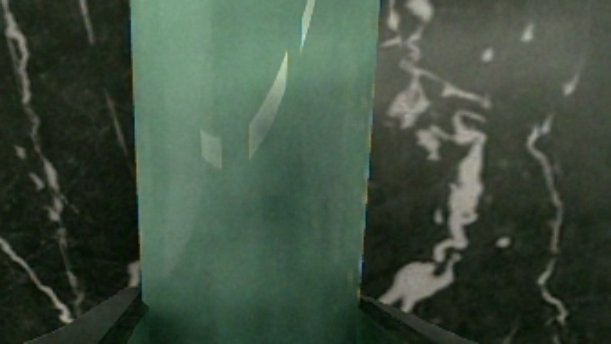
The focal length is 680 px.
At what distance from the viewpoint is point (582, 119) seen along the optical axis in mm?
148

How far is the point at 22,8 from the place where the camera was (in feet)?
0.418

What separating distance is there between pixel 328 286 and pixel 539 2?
0.079 m

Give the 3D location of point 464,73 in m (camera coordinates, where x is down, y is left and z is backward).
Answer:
(-0.020, -0.031, -0.142)

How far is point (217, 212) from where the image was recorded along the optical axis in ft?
0.274

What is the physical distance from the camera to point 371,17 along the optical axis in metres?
0.085

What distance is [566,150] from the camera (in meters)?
0.150

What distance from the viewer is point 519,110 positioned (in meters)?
0.146

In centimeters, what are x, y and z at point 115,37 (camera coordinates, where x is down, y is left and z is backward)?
(-2.7, 3.8, -13.1)

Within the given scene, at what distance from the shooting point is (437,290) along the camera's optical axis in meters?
0.159

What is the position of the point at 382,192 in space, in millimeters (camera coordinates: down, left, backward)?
(4, -16, -149)

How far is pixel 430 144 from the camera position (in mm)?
147

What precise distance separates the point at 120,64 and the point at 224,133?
0.205 feet

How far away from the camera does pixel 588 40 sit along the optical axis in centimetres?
14.2
